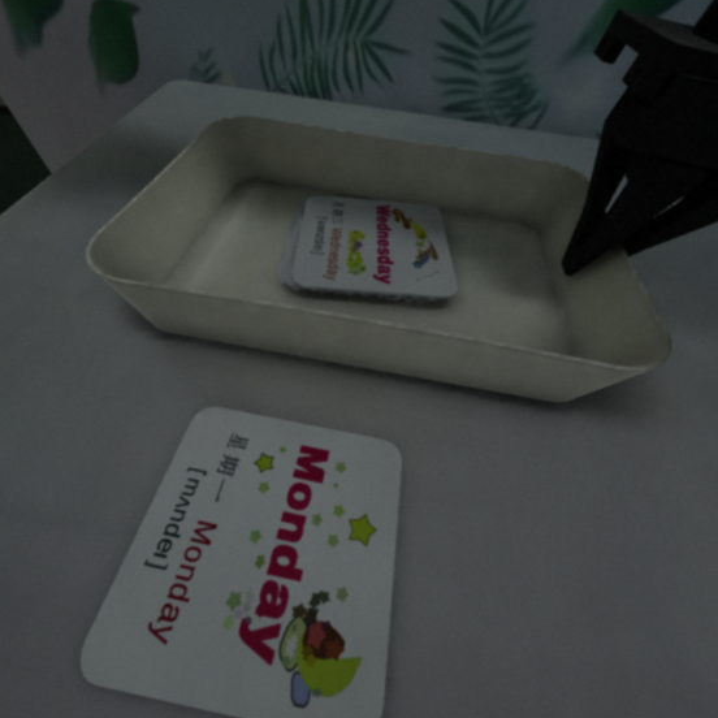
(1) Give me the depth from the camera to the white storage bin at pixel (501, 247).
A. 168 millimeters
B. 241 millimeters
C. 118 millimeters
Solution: B
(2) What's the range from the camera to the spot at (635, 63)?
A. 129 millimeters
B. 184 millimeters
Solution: A
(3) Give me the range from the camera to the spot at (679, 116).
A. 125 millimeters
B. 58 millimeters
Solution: A
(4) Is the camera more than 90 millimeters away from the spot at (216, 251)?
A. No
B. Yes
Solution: B
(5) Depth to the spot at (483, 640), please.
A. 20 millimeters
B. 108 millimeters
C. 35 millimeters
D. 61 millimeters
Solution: B
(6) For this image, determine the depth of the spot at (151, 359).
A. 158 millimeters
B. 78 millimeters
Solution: A
